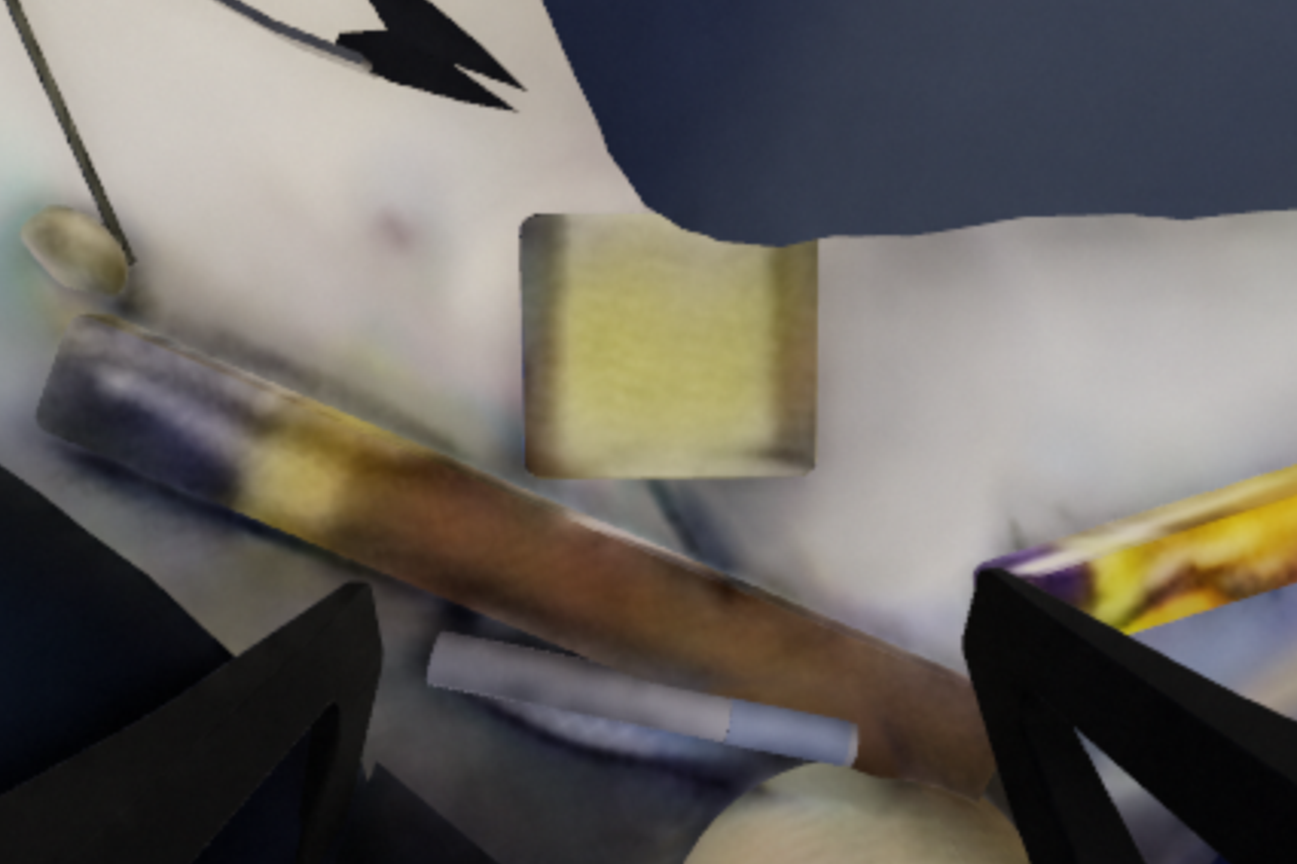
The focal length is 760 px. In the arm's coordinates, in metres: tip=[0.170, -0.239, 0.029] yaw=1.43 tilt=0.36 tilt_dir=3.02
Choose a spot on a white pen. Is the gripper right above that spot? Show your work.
White pen: at (761, 734)
Spot straight below the gripper: (658, 489)
Offset right in the picture ≈ 0.022 m
Offset up in the picture ≈ -0.049 m
Picture right, in the arm's axes = (cos(yaw), sin(yaw)) = (cos(1.43), sin(1.43)) = (0.140, 0.990)
Picture up, in the arm's axes = (-sin(yaw), cos(yaw)) = (-0.990, 0.140)
Move = offset right × picture right + offset up × picture up = 0.022 × (0.140, 0.990) + (-0.049) × (-0.990, 0.140) = (0.052, 0.015) m
Goal = tip + move = (0.170, -0.239) + (0.052, 0.015) = (0.222, -0.224) m
Length of the move = √(0.052² + 0.015²) = 0.054 m
Lined up (within 0.02 m)? 0.054 ≥ 0.02, so no
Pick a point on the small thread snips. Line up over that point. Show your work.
Small thread snips: at (422, 29)
Spot straight below the gripper: (658, 489)
Offset right in the picture ≈ -0.048 m
Offset up in the picture ≈ 0.096 m
Picture right, in the arm's axes = (cos(yaw), sin(yaw)) = (cos(1.43), sin(1.43)) = (0.140, 0.990)
Picture up, in the arm's axes = (-sin(yaw), cos(yaw)) = (-0.990, 0.140)
Move = offset right × picture right + offset up × picture up = -0.048 × (0.140, 0.990) + 0.096 × (-0.990, 0.140) = (-0.102, -0.034) m
Goal = tip + move = (0.170, -0.239) + (-0.102, -0.034) = (0.068, -0.273) m
Length of the move = √((-0.102)² + (-0.034)²) = 0.108 m
Lined up before the move (within 0.02 m)? 0.108 ≥ 0.02, so no
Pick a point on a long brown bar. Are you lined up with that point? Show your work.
Long brown bar: at (318, 471)
Spot straight below the gripper: (658, 489)
Offset right in the picture ≈ -0.070 m
Offset up in the picture ≈ 0.005 m
Picture right, in the arm's axes = (cos(yaw), sin(yaw)) = (cos(1.43), sin(1.43)) = (0.140, 0.990)
Picture up, in the arm's axes = (-sin(yaw), cos(yaw)) = (-0.990, 0.140)
Move = offset right × picture right + offset up × picture up = -0.070 × (0.140, 0.990) + 0.005 × (-0.990, 0.140) = (-0.015, -0.069) m
Goal = tip + move = (0.170, -0.239) + (-0.015, -0.069) = (0.155, -0.308) m
Length of the move = √((-0.015)² + (-0.069)²) = 0.071 m
Lined up (within 0.02 m)? 0.071 ≥ 0.02, so no
